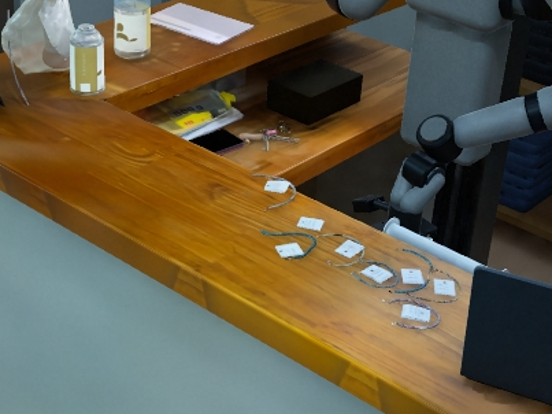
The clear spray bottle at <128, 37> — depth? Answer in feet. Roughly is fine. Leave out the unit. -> 7
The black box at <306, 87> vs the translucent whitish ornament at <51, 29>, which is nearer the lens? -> translucent whitish ornament
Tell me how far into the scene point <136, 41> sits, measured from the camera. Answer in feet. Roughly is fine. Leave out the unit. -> 7
